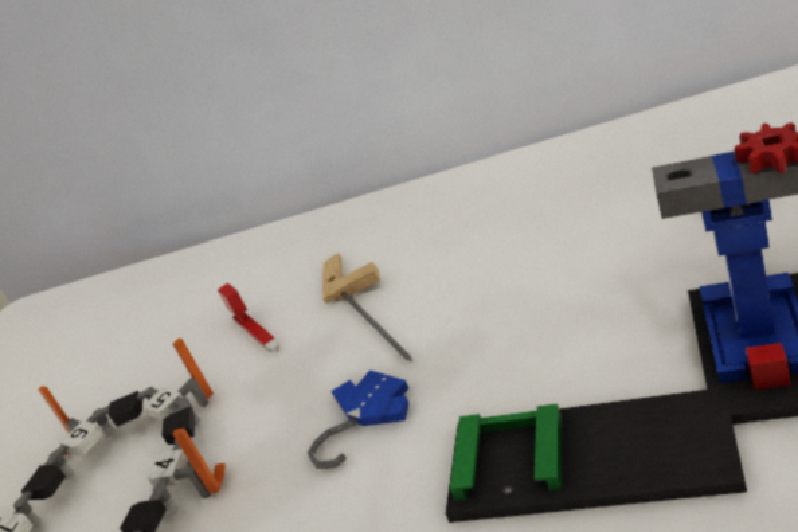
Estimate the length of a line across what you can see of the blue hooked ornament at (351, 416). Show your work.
True size ≈ 7.4 cm
Edges: (311, 444), (404, 380)
Apparent size = sqrt((404 - 311)^2 + (444 - 380)^2) = 113 px
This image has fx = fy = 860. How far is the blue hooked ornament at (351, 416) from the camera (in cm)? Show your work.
Distance = focal length * true size / apparent size = 860 * 7.4 / 113 = 56.3 cm
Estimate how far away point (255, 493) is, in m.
0.554
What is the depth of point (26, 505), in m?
0.576
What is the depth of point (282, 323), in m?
0.712
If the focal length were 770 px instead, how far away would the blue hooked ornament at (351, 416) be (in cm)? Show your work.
Distance = focal length * true size / apparent size = 770 * 7.4 / 113 = 50.4 cm
